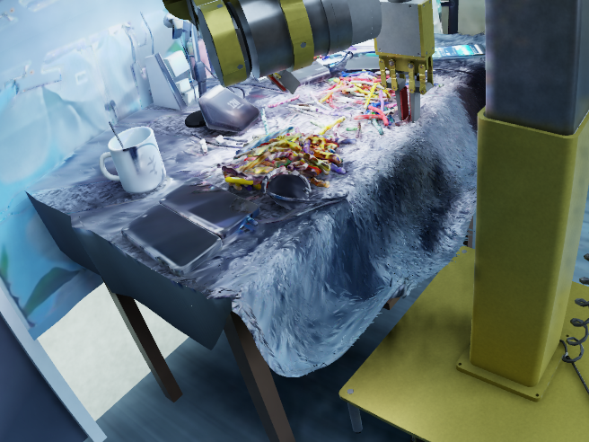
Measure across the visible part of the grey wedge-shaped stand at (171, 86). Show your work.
Physical size ≈ 11.1 cm
Endpoints: (165, 57), (176, 109)
Apparent size = √((176 - 165)² + (109 - 57)²) = 53 px
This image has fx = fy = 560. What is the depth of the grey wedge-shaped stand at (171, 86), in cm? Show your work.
Distance = focal length · physical size / apparent size = 560 · 11.1 / 53 = 117.3 cm
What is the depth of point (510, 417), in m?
0.909
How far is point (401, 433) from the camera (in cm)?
120.4
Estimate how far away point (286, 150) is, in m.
0.836
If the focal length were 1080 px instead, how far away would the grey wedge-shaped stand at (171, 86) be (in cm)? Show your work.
Distance = focal length · physical size / apparent size = 1080 · 11.1 / 53 = 226.2 cm
